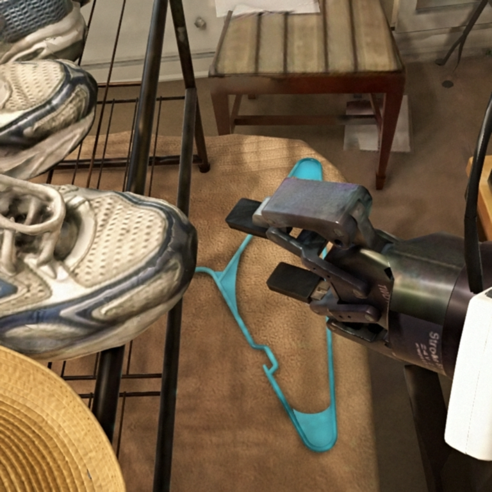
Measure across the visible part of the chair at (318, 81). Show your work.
Physical size ≈ 49.0 cm
Edge pixels: (212, 60), (402, 99)
Apparent size = √((402 − 212)² + (99 − 60)²) = 194 px
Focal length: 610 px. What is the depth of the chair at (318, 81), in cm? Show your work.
Depth = focal length × physical size / apparent size = 610 × 49.0 / 194 = 154.1 cm
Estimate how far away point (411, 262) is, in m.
0.310
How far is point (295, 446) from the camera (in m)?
0.635
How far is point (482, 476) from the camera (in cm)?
94.3
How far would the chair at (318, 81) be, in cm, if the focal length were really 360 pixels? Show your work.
Depth = focal length × physical size / apparent size = 360 × 49.0 / 194 = 90.9 cm
